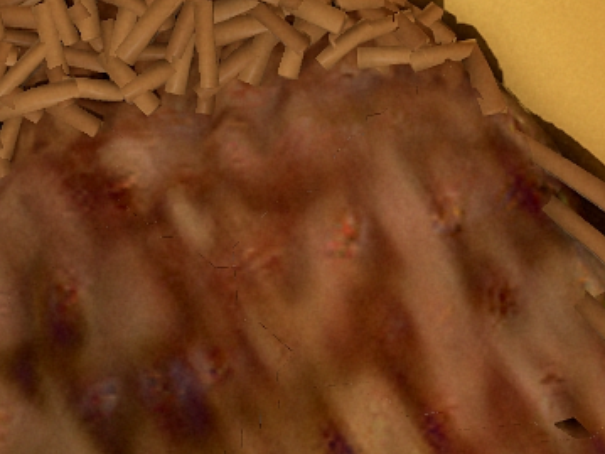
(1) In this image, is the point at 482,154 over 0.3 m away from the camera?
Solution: No
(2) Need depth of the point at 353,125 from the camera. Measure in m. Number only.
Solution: 0.201
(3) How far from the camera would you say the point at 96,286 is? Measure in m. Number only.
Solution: 0.201
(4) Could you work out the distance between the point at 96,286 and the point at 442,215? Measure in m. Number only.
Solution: 0.050
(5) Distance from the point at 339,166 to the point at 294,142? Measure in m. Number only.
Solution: 0.007
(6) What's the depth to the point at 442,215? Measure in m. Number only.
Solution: 0.197
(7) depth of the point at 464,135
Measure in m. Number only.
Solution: 0.198
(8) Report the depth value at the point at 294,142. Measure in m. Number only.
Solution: 0.201
